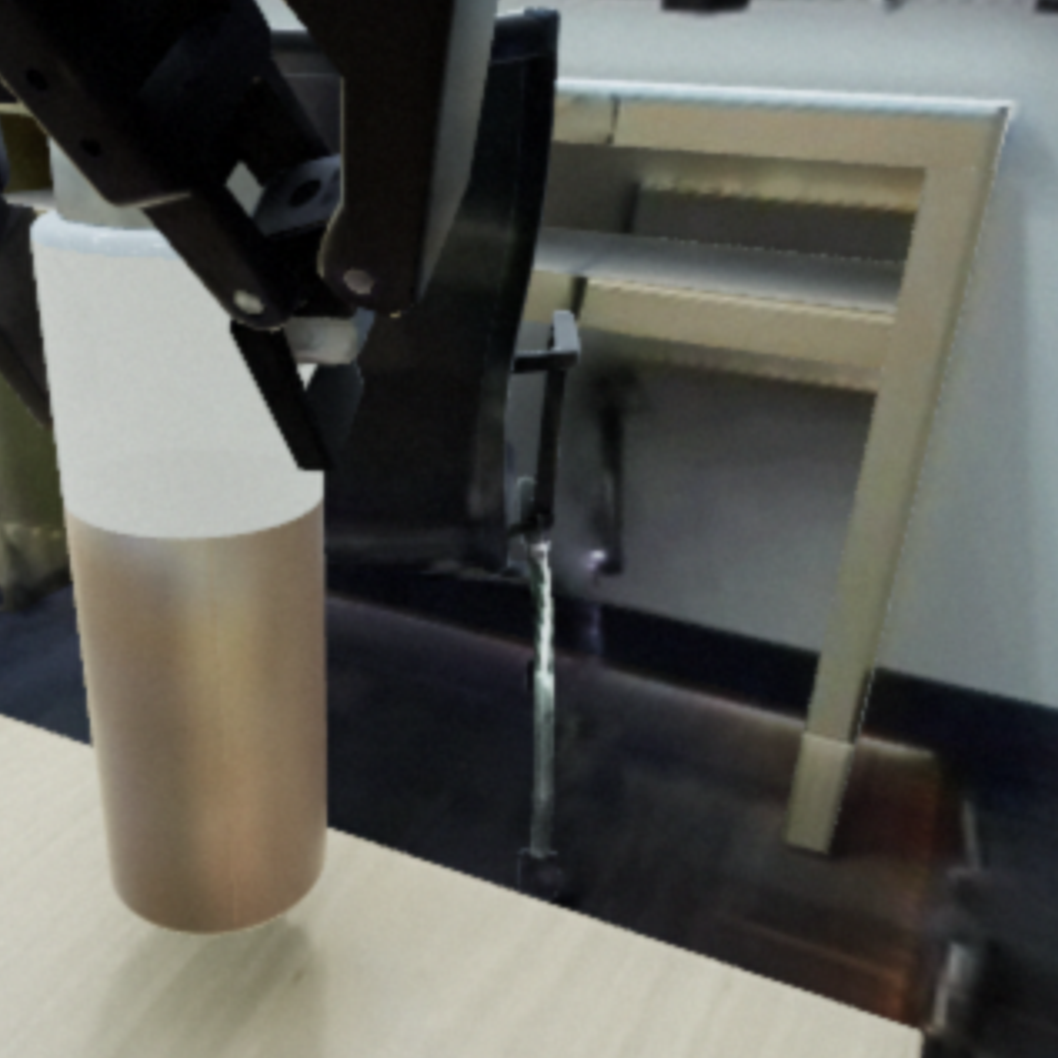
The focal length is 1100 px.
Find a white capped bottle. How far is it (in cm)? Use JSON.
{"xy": [231, 729], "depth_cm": 20.7}
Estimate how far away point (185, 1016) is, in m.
0.240
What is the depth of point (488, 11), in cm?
12.8
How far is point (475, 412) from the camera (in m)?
1.093
